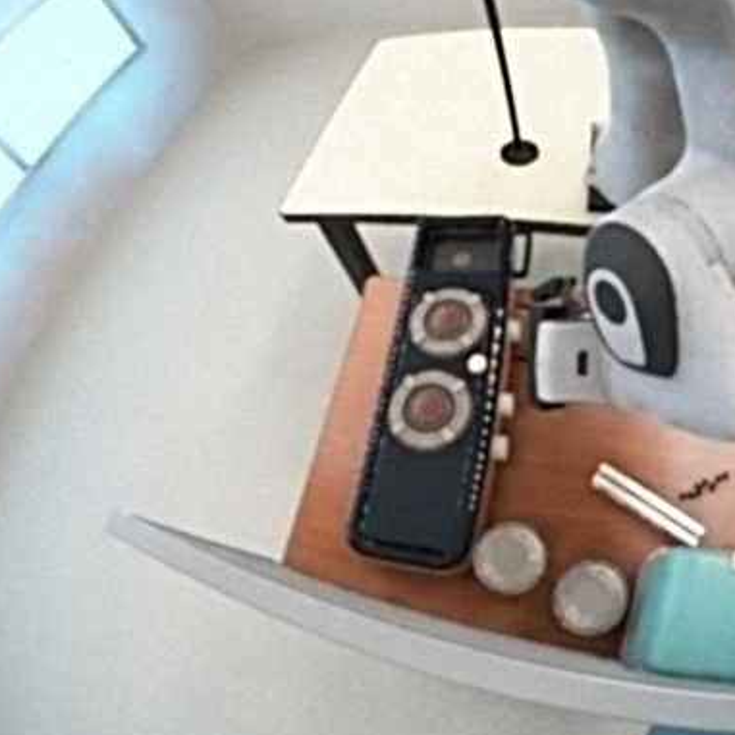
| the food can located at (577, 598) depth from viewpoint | 38.6 centimeters |
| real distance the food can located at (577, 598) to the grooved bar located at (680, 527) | 14.7 centimeters |
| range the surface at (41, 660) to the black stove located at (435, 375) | 189.2 centimeters |
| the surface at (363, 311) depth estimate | 71.1 centimeters |
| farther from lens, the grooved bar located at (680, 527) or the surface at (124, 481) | the surface at (124, 481) |
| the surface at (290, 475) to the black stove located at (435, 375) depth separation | 89.5 centimeters |
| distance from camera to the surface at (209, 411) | 166.0 centimeters |
